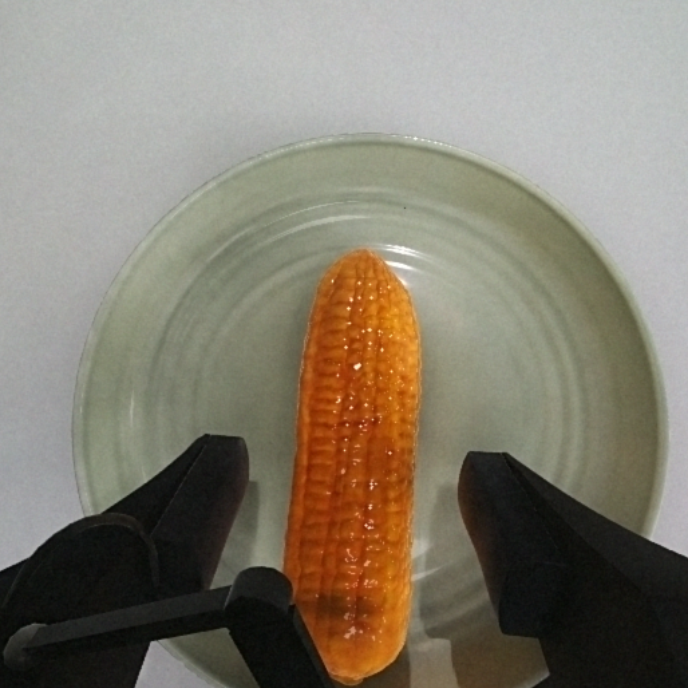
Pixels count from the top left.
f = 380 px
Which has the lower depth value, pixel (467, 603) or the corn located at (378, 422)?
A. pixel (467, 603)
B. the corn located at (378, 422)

B

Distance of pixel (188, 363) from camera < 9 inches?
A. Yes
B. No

A

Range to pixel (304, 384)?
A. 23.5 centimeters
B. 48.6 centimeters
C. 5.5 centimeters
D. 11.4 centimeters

D

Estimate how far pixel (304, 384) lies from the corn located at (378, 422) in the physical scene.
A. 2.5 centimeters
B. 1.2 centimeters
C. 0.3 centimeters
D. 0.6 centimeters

A

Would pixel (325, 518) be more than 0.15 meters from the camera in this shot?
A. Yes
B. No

B

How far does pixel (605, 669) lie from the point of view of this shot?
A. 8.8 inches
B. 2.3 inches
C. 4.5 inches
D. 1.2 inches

B

